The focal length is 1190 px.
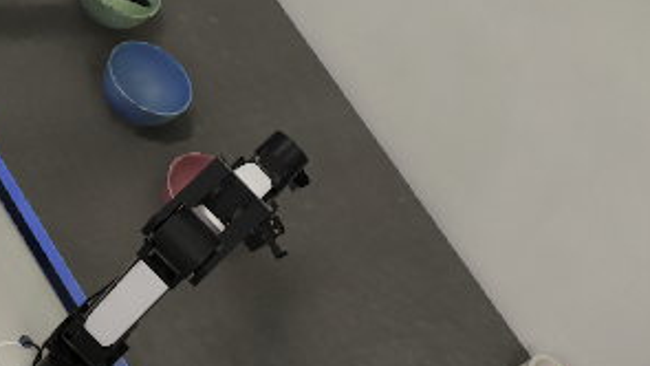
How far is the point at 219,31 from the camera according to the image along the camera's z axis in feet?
7.086

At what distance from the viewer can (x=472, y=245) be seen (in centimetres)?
217.2

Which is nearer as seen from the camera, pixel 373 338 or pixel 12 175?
pixel 12 175

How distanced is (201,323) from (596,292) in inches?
27.78

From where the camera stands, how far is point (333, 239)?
6.620ft

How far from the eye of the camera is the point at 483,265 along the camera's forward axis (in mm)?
2167

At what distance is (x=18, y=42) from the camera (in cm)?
185.4

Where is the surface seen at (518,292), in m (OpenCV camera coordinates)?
(0.347, 0.195, 2.132)

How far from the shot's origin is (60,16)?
194.2cm

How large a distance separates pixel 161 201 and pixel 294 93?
1.575 feet

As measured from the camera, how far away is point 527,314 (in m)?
2.131

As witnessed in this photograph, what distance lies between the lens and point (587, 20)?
192.9 centimetres

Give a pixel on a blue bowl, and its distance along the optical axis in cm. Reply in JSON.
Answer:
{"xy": [159, 76], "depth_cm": 194.7}

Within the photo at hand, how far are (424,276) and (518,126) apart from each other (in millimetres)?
312

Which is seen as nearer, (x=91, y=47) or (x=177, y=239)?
(x=177, y=239)

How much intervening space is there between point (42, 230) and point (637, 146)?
948 mm

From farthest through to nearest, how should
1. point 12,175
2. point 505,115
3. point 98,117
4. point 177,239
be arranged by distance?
point 505,115, point 98,117, point 12,175, point 177,239

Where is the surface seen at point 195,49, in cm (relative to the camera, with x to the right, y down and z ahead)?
(-23.0, -23.6, 209.2)
